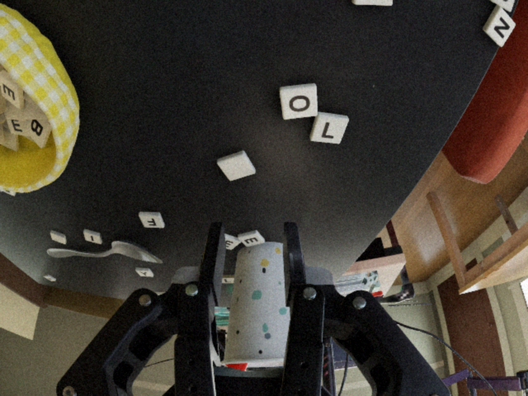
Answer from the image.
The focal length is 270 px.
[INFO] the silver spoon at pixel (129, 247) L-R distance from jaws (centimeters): 14 left
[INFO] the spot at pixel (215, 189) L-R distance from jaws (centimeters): 3 left
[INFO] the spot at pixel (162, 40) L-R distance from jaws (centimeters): 4 left
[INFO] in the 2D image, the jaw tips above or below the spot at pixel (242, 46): below
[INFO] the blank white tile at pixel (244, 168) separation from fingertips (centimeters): 5
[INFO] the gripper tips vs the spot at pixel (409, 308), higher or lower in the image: higher
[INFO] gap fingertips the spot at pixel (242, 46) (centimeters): 9
